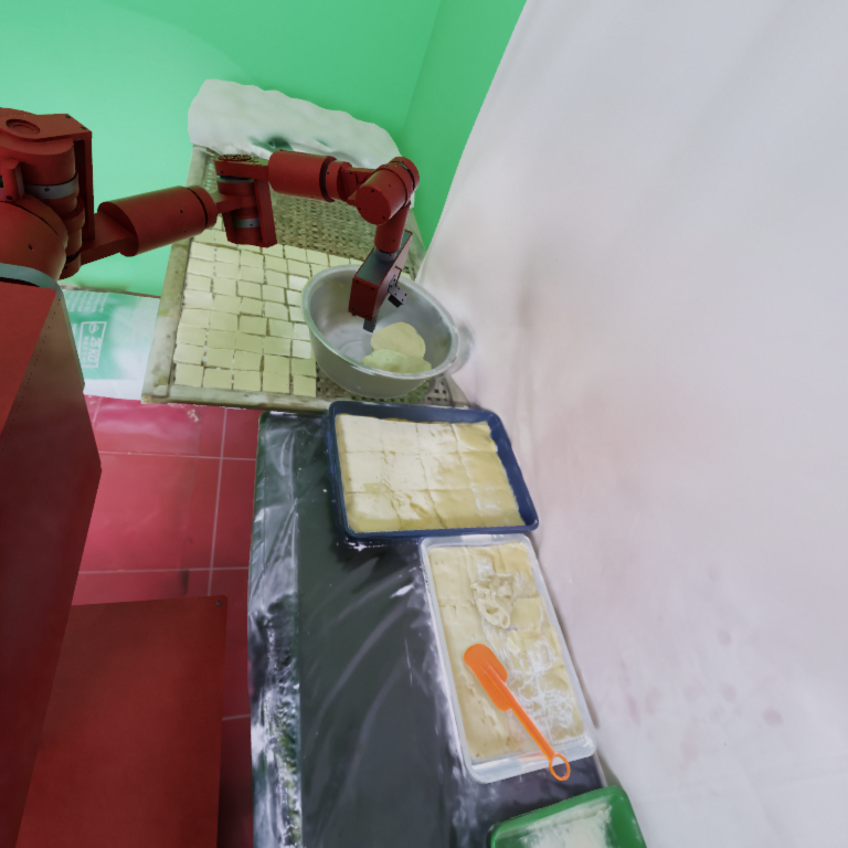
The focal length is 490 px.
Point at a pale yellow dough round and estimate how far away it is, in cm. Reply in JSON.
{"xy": [407, 339], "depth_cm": 100.7}
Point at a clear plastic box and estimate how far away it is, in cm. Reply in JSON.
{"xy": [579, 748], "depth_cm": 63.5}
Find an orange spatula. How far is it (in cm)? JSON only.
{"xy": [487, 674], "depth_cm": 64.3}
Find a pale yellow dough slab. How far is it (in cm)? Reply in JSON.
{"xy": [488, 725], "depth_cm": 61.6}
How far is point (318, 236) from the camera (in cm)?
117.5
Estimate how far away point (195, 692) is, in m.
1.027
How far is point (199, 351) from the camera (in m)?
0.830
